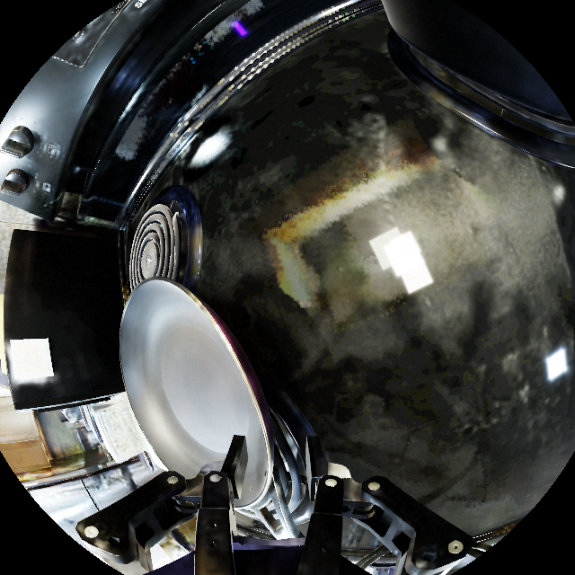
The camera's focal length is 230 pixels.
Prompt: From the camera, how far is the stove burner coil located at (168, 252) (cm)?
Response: The depth is 21.9 cm.

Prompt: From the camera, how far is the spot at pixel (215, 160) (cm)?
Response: The depth is 20.6 cm.

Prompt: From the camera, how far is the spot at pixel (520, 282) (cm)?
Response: The depth is 7.9 cm.

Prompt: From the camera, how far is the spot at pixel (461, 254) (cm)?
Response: The depth is 10.0 cm.

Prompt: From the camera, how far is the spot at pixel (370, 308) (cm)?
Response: The depth is 12.8 cm.

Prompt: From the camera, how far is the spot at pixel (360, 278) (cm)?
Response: The depth is 13.1 cm.

